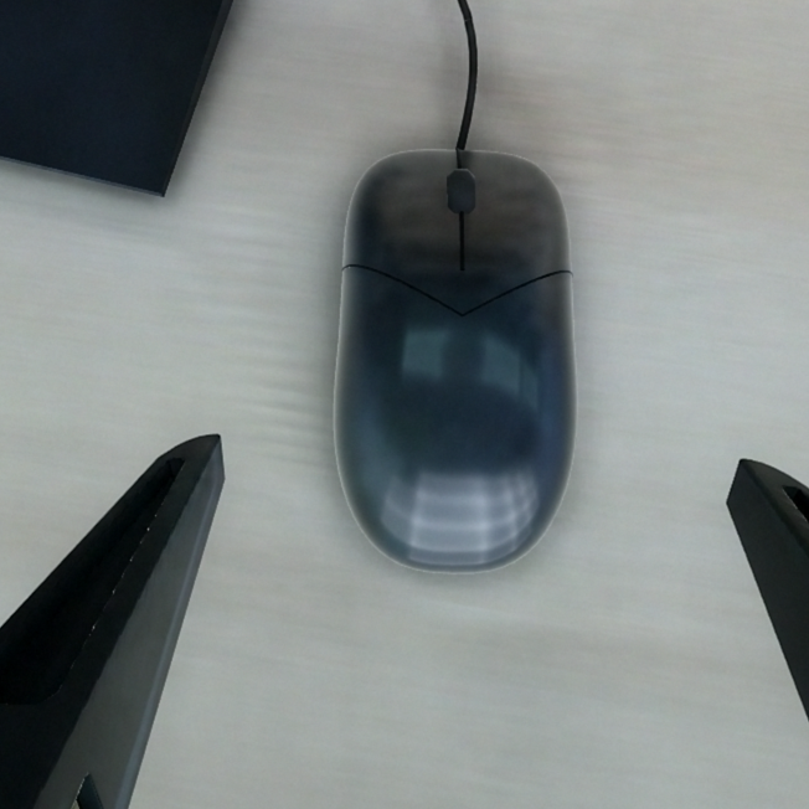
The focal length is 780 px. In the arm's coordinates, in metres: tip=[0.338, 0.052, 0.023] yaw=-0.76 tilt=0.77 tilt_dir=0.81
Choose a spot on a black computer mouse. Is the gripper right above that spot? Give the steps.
Black computer mouse: at (449, 360)
Going straight down, the gripper lands at: (466, 495)
Offset right in the picture ≈ -0.004 m
Offset up in the picture ≈ 0.026 m
Picture right, in the arm's axes = (cos(yaw), sin(yaw)) = (cos(-0.76), sin(-0.76)) = (0.725, -0.689)
Picture up, in the arm's axes = (-sin(yaw), cos(yaw)) = (0.689, 0.725)
Move = offset right · picture right + offset up · picture up = -0.004 · (0.725, -0.689) + 0.026 · (0.689, 0.725) = (0.015, 0.022) m
Target = tip + move = (0.338, 0.052) + (0.015, 0.022) = (0.353, 0.074) m
Length of the move = √(0.015² + 0.022²) = 0.027 m
Lined up (within 0.02 m)? 0.027 ≥ 0.02, so no
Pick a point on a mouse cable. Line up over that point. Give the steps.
Mouse cable: at (464, 127)
Going straight down, the gripper lands at: (466, 495)
Offset right in the picture ≈ 0.000 m
Offset up in the picture ≈ 0.092 m
Picture right, in the arm's axes = (cos(yaw), sin(yaw)) = (cos(-0.76), sin(-0.76)) = (0.725, -0.689)
Picture up, in the arm's axes = (-sin(yaw), cos(yaw)) = (0.689, 0.725)
Move = offset right · picture right + offset up · picture up = 0.000 · (0.725, -0.689) + 0.092 · (0.689, 0.725) = (0.063, 0.067) m
Target = tip + move = (0.338, 0.052) + (0.063, 0.067) = (0.401, 0.119) m
Length of the move = √(0.063² + 0.067²) = 0.092 m
Already lined up (within 0.02 m)? 0.092 ≥ 0.02, so no
